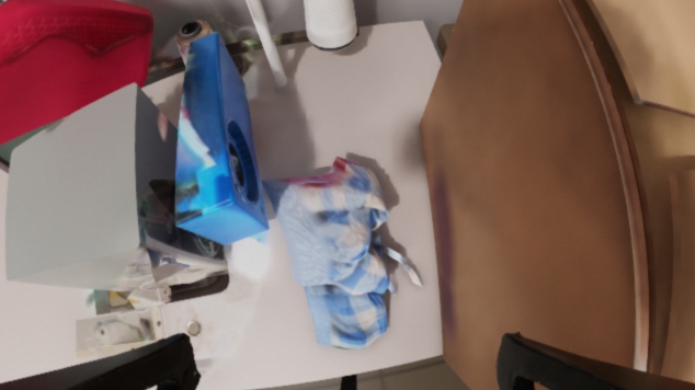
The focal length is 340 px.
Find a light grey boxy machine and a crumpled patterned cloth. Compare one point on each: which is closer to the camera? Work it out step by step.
Light grey boxy machine: at (180, 197), depth: about 27.6 cm
Crumpled patterned cloth: at (320, 226), depth: about 36.1 cm
Comparison: 27.6 < 36.1
Closer to the camera: light grey boxy machine
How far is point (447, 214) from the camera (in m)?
0.378
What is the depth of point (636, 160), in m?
0.090
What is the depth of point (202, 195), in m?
0.272
